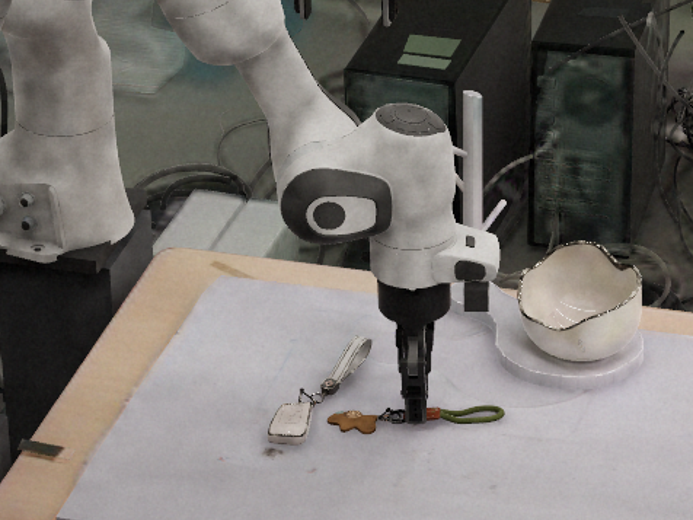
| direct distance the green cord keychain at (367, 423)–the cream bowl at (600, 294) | 1.0 feet |
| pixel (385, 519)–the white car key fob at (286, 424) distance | 0.6 feet |
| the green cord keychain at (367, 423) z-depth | 12.9 feet |
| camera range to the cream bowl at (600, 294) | 13.3 feet |
